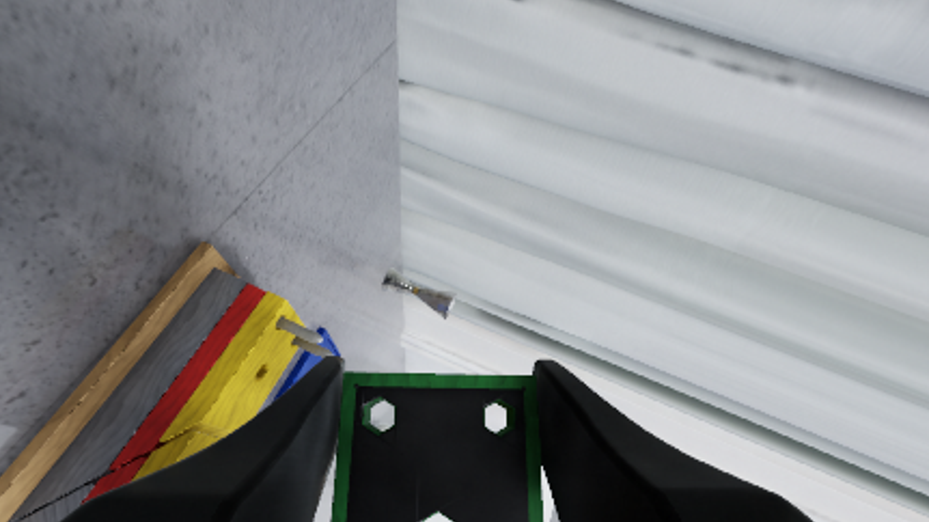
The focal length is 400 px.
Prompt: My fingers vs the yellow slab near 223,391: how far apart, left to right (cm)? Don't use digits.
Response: Twelve centimetres to the left.

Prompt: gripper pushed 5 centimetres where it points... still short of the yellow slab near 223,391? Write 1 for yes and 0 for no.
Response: 1

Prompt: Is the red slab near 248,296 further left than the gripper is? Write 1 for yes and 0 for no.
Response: 1

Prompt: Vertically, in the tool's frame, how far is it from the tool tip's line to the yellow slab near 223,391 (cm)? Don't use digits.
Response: Six centimetres down.

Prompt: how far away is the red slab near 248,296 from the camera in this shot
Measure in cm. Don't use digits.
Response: Twenty-five centimetres.

